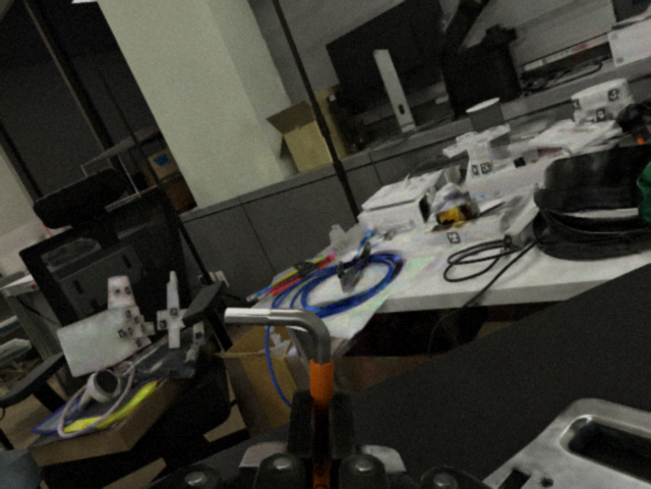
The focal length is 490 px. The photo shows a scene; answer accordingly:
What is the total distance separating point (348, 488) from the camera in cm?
11.0

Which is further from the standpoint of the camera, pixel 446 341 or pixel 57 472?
pixel 446 341

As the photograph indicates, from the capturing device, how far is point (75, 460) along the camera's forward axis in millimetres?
1233

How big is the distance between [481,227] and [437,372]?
37.3 cm

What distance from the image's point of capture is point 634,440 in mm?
278

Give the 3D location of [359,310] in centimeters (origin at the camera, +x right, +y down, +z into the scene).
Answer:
(5.0, 9.7, 71.8)

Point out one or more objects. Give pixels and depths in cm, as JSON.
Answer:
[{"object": "shallow cardboard box", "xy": [117, 420], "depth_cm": 117.4}, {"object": "screen", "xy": [411, 57], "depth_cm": 195.7}]

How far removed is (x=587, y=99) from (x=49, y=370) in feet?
5.037

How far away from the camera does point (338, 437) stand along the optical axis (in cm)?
13.4

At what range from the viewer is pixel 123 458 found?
4.133 feet

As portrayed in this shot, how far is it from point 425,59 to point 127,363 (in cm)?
155.5

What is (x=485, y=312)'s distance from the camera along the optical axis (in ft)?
6.601

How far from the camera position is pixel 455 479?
0.113m

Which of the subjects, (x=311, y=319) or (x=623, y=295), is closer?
(x=311, y=319)

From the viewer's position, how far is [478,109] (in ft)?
4.104

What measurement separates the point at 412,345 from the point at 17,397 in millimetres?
1144

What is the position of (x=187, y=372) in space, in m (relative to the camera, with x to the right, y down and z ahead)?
(-0.369, 0.342, 1.299)
